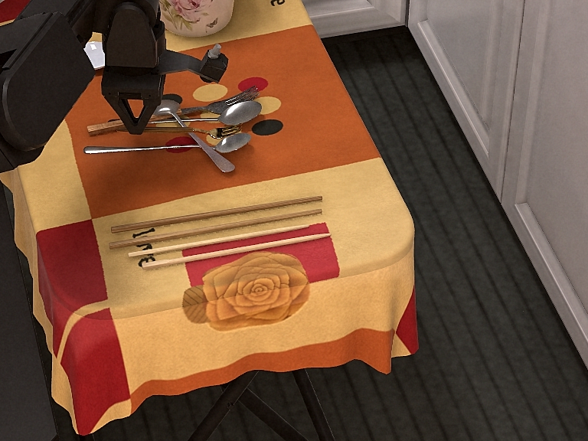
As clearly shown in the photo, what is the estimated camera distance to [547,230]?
8.159 ft

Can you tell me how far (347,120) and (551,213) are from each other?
45.3 cm

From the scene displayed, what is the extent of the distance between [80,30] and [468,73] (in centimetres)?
97.7

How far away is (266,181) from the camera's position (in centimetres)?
204.8

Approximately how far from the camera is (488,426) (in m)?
2.48

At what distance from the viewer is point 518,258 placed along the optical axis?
272.6 centimetres

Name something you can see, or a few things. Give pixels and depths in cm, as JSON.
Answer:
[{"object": "pale chopstick", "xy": [311, 237], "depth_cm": 197.2}, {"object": "brown chopstick", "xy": [122, 243], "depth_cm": 196.0}, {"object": "gold fork", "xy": [215, 132], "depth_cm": 205.9}, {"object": "silver spoon", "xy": [253, 108], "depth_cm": 212.3}]

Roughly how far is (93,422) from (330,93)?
0.50m

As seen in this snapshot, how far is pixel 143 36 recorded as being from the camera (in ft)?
6.31

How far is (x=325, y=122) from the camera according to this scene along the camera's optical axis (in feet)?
6.98

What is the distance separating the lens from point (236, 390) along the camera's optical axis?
7.056 ft

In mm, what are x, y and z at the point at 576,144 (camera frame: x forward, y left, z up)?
(2318, -371, 100)

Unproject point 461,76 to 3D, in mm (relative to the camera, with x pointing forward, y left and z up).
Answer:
(2753, -261, 224)

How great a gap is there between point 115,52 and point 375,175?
13.45 inches

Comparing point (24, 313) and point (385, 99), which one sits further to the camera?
point (385, 99)

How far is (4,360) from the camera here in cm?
222.2

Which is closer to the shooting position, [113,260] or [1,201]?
[113,260]

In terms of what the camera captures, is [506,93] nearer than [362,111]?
Yes
